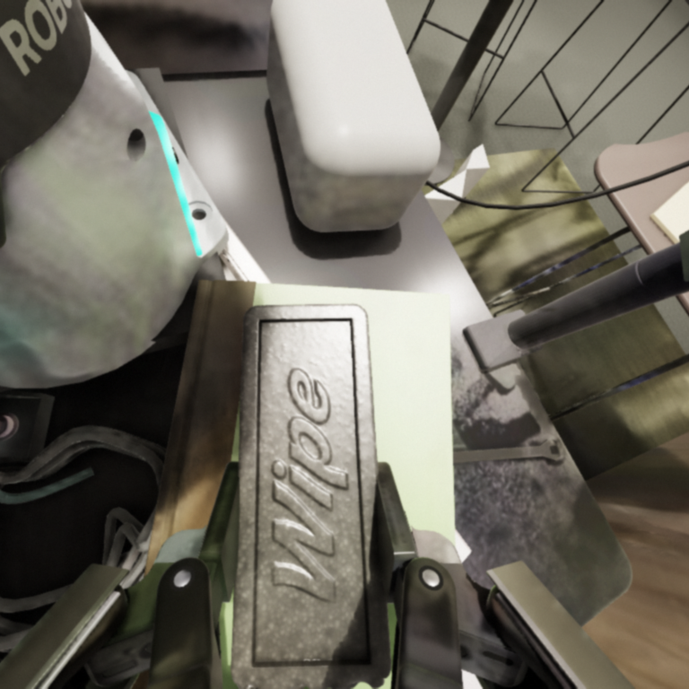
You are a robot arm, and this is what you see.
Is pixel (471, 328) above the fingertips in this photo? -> yes
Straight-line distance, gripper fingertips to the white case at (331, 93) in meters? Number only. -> 0.232
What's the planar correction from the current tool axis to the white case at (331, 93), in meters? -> right by 0.014, then up by 0.166
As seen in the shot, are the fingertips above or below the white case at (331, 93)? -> below
